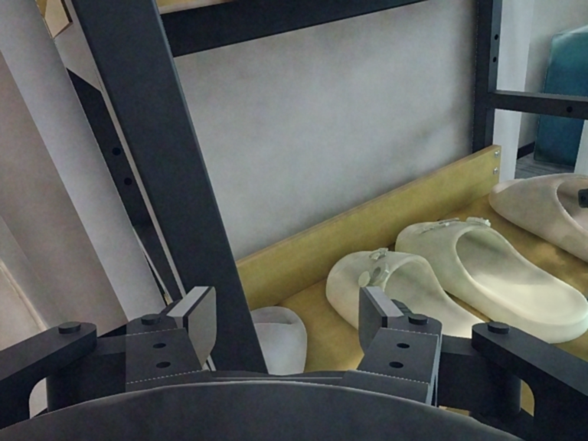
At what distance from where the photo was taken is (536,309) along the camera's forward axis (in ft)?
1.378

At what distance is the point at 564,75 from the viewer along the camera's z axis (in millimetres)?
1626

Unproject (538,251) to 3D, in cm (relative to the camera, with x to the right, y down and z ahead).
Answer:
(33.2, 4.2, 54.6)

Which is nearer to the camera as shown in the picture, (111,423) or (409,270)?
(111,423)

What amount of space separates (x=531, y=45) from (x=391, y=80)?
1490 millimetres

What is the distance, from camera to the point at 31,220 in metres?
0.995

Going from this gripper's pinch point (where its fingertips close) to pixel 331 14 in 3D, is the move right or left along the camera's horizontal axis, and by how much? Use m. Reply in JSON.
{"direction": "right", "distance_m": 0.029}

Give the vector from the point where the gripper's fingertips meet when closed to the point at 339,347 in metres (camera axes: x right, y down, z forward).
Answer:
(0.054, 0.109, 0.306)

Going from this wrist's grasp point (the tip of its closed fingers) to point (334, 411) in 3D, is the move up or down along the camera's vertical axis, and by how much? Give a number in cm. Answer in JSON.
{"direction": "up", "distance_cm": 2.6}

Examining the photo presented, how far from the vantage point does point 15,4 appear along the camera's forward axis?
34.6 cm

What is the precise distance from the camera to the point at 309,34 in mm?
488

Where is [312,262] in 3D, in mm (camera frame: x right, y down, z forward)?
(26, 58, 549)

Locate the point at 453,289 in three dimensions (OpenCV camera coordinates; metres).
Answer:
(0.194, 0.084, 0.488)

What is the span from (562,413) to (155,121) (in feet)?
0.444

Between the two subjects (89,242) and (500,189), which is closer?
(500,189)

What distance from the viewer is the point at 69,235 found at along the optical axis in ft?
3.449

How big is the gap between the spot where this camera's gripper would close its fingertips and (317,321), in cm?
36.1

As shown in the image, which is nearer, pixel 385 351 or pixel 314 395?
pixel 314 395

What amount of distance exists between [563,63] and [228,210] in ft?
5.616

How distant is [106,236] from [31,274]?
13.98 inches

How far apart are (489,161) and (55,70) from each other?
2.075 ft

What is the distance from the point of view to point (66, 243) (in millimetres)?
1055

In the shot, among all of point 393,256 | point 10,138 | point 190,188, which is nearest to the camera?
point 190,188

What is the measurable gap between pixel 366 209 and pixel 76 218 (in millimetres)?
821

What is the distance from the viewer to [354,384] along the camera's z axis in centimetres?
5.8

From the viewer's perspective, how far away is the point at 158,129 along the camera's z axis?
0.140m

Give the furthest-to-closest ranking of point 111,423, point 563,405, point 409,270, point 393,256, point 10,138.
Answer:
point 10,138 > point 409,270 > point 393,256 > point 563,405 > point 111,423
